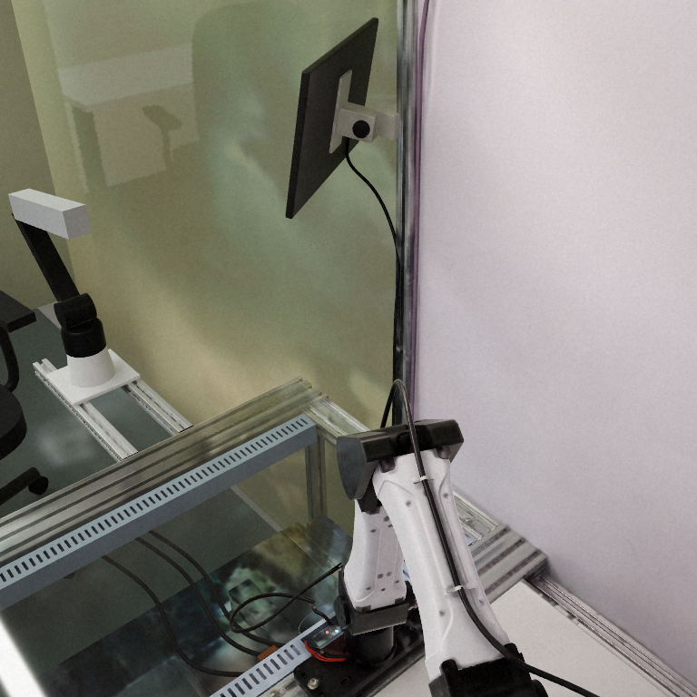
the surface at [579, 630] camera distance (m) ... 1.095
direct distance the surface at [348, 490]–the surface at [328, 129] (m) ... 0.521
the surface at [328, 129] range from camera (m) ... 1.087
3D dist the surface at [314, 672] to the surface at [420, 529] (m) ... 0.436
depth of the surface at [286, 656] (m) ... 1.065
camera proximity the surface at [314, 672] vs the surface at [348, 490] ... surface at [348, 490]
range to the surface at [360, 502] (m) ... 0.794
